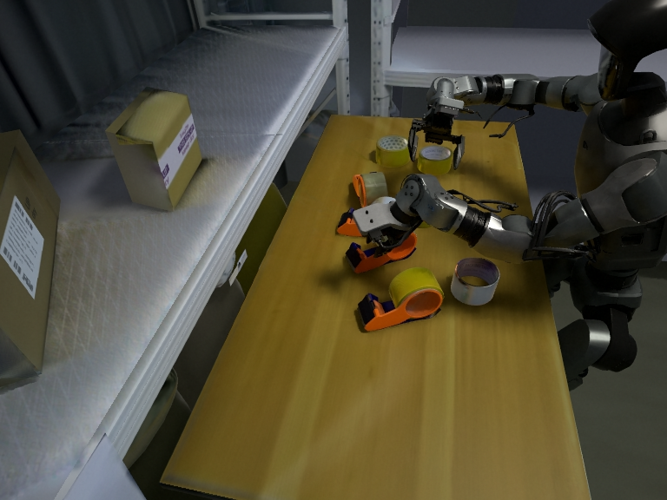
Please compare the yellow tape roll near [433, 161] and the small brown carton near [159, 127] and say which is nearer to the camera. The small brown carton, by the look of it.
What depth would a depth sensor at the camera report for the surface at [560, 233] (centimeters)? 66.4cm, roughly.
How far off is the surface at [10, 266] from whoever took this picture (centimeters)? Roughly 47.9cm from the viewpoint.
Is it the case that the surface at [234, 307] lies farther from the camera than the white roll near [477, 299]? Yes.
